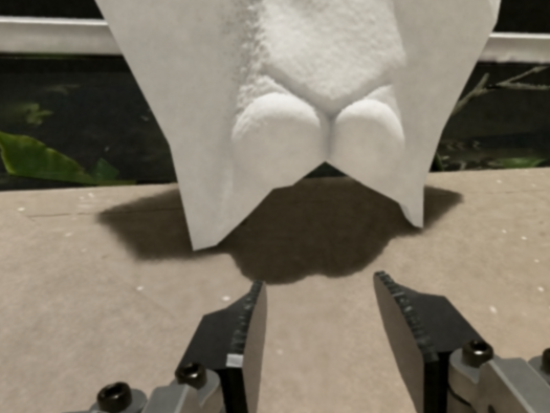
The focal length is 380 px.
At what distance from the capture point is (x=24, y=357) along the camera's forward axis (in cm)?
21.3

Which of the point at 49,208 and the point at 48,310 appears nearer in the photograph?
the point at 48,310

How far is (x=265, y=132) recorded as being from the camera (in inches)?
8.89

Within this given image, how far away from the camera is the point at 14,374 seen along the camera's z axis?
204 mm

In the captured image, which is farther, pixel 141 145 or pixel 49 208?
pixel 141 145

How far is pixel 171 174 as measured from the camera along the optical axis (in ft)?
5.213

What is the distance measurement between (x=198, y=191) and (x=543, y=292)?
248mm

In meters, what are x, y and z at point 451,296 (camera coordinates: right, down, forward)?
(0.117, 0.060, 0.243)

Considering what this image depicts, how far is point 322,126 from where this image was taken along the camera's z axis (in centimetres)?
23.2

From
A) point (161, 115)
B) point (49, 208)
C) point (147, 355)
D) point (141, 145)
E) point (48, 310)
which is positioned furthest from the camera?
point (141, 145)

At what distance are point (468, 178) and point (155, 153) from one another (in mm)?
1561

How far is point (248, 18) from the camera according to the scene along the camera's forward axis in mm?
240

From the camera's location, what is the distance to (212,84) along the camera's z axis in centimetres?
25.7

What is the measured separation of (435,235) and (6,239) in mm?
329

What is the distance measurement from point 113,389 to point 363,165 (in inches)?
8.30

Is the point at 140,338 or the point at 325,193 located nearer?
the point at 140,338

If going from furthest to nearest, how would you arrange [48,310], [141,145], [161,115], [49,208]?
[141,145] > [49,208] > [161,115] > [48,310]

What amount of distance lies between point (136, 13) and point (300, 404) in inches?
9.61

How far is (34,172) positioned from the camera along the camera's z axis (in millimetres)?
706

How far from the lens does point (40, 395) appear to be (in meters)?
0.194

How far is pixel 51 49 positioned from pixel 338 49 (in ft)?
0.782

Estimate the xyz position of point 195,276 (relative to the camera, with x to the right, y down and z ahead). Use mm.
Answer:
(-54, 48, 265)

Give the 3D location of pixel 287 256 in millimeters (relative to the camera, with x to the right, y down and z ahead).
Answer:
(10, 37, 281)
